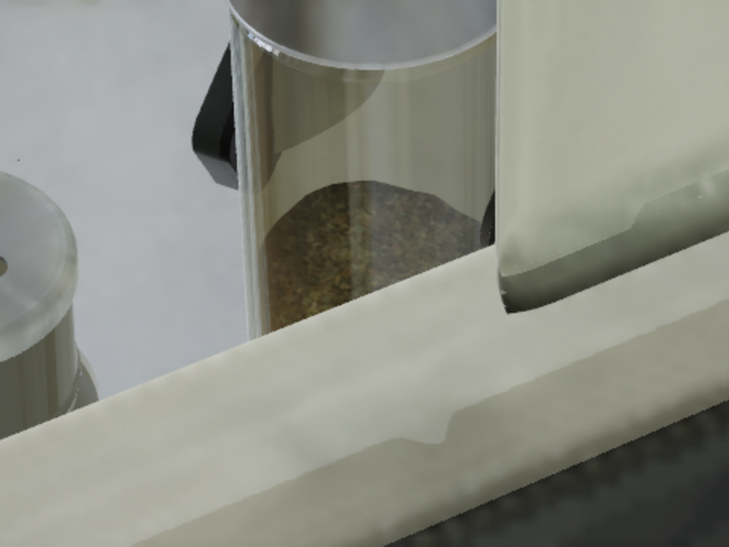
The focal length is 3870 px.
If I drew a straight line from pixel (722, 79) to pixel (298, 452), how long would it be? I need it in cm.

5.0

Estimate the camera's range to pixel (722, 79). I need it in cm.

34.4

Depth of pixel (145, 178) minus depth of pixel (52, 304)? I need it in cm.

18.4

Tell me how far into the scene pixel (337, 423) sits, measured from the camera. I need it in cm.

34.8

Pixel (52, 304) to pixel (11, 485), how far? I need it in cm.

20.4

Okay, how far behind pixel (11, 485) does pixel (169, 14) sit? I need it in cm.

42.2

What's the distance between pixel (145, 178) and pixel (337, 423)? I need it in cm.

38.5

